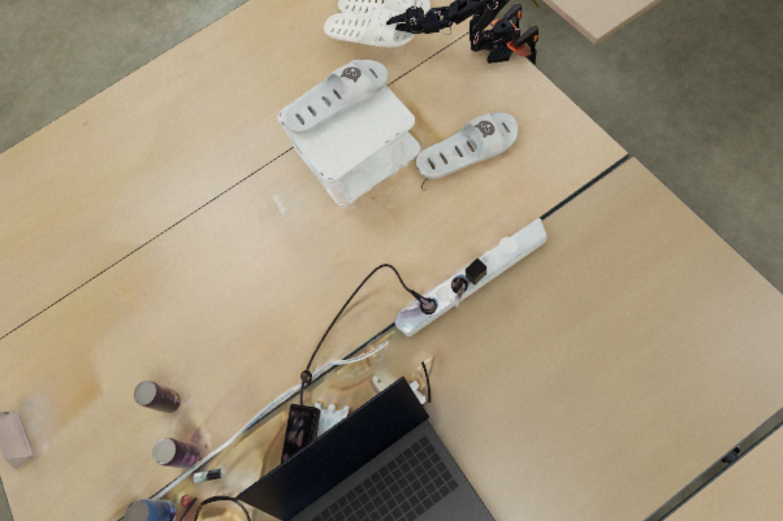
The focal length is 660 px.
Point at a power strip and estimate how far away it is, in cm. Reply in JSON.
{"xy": [523, 239], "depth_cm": 146.3}
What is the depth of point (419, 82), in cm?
176.4
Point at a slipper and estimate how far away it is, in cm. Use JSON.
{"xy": [481, 131], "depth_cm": 159.1}
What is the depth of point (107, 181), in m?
1.801
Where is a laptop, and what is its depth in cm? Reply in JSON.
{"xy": [357, 493], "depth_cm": 131.2}
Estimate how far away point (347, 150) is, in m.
1.518
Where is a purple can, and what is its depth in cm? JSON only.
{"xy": [187, 451], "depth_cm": 135.9}
